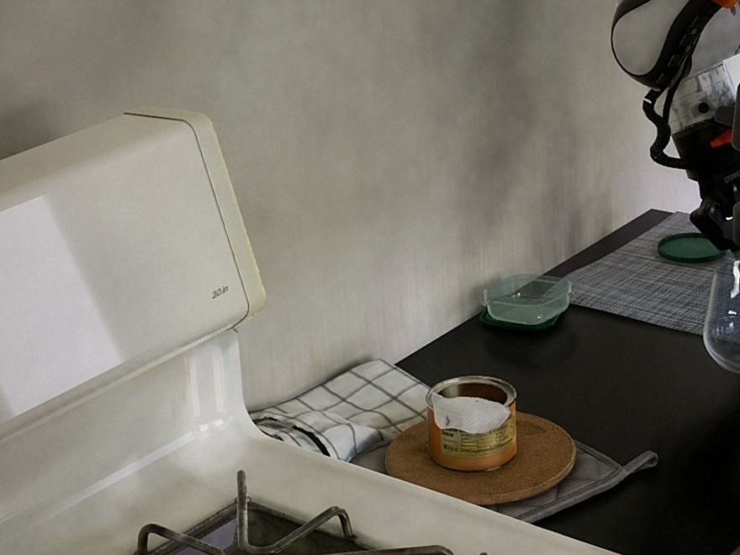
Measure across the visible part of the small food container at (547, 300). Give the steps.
Physical span: about 10.0 cm
Edges: (481, 299), (569, 299)
Span in pixels = 569 - 481 = 88 px
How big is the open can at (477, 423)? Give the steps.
Physical span: about 8.3 cm
Edges: (428, 424), (515, 423)
Span in pixels = sqrt((515 - 428)^2 + (424 - 423)^2) = 87 px
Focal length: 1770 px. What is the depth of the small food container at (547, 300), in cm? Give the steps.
Distance = focal length * physical span / span in pixels = 1770 * 10.0 / 88 = 201.1 cm
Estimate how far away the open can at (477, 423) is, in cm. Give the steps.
Distance = focal length * physical span / span in pixels = 1770 * 8.3 / 87 = 168.9 cm
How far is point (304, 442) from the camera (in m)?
1.716
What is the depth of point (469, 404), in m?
1.644
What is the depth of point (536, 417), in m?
1.770
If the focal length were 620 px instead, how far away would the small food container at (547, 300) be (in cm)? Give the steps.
Distance = focal length * physical span / span in pixels = 620 * 10.0 / 88 = 70.5 cm
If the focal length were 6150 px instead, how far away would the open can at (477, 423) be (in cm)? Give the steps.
Distance = focal length * physical span / span in pixels = 6150 * 8.3 / 87 = 586.7 cm
